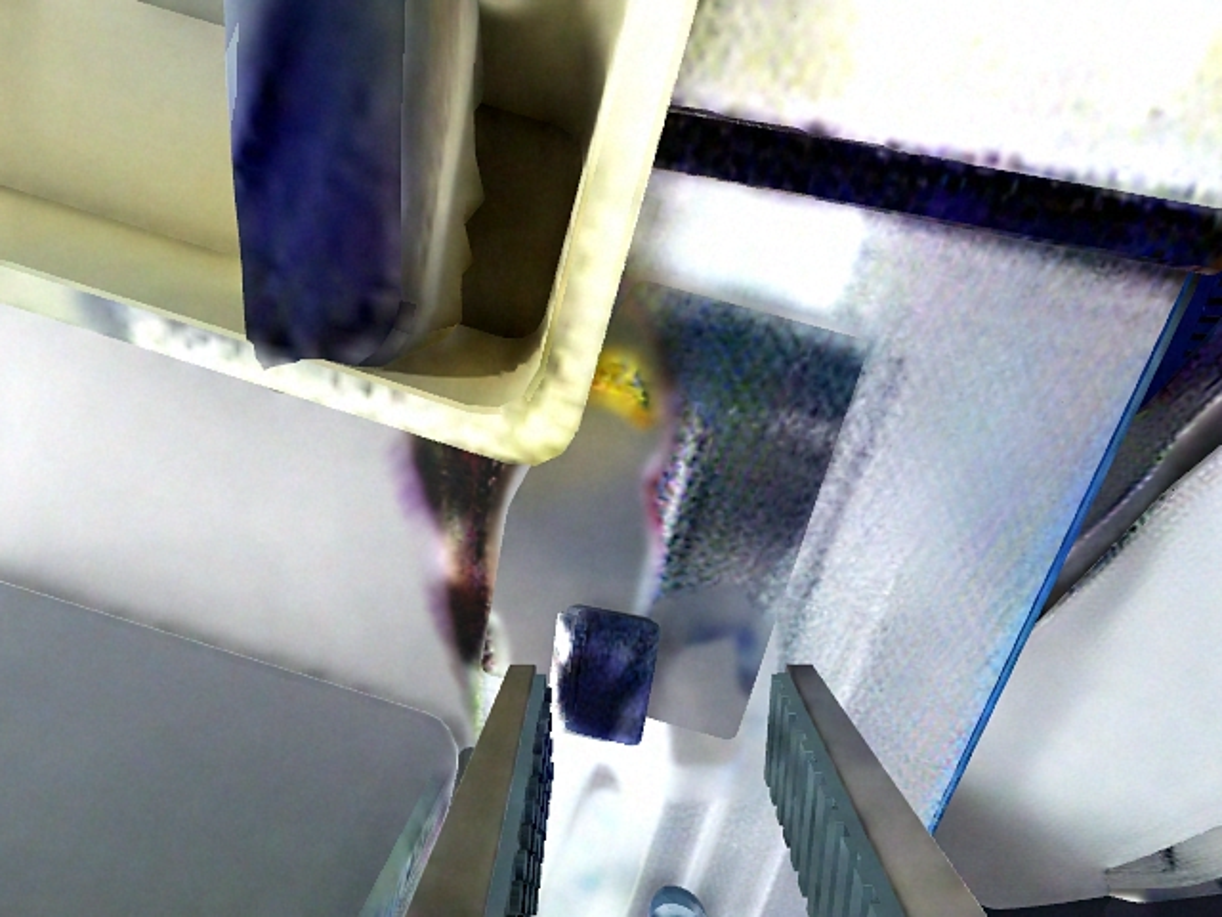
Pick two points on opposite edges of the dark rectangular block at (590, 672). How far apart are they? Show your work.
True size ≈ 2.8 cm
Endpoints: (552, 666), (650, 683)
Apparent size = √((650 − 552)² + (683 − 666)²) = 99 px
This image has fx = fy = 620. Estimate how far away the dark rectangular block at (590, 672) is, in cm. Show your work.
Distance from the camera = focal length × true size / apparent size = 620 × 2.8 / 99 = 17.5 cm
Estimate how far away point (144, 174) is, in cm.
15.5
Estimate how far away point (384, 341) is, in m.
0.088
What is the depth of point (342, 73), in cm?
7.5
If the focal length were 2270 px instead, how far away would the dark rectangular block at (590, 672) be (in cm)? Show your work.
Distance from the camera = focal length × true size / apparent size = 2270 × 2.8 / 99 = 64.2 cm
